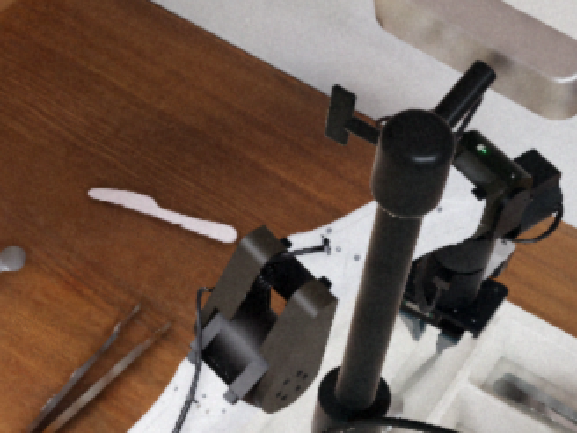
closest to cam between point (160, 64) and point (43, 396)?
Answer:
point (43, 396)
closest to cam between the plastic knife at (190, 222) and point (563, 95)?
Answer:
point (563, 95)
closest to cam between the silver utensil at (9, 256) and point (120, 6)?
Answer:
the silver utensil at (9, 256)
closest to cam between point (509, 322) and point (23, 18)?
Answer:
point (509, 322)
